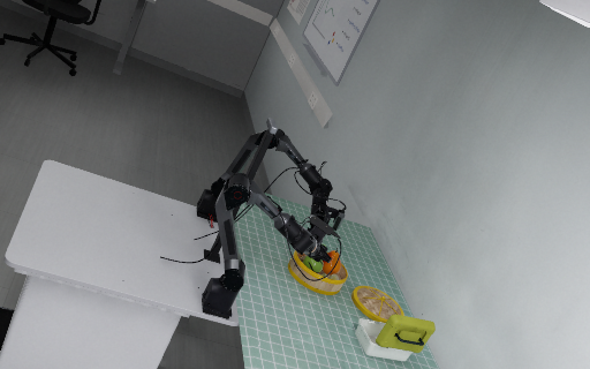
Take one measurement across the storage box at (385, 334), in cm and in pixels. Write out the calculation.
Physical size ≈ 23.9 cm
Opposite edges: (356, 330), (427, 342)
Size in the image = √((427 - 356)² + (342 - 330)²) = 72 px
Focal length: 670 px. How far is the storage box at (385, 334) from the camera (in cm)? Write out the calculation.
Distance from the camera = focal length · physical size / size in the image = 670 · 23.9 / 72 = 222.4 cm
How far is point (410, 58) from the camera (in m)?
3.440
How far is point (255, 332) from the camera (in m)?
2.056
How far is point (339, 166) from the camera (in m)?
3.858
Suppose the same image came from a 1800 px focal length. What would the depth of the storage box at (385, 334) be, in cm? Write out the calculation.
Distance from the camera = focal length · physical size / size in the image = 1800 · 23.9 / 72 = 597.5 cm
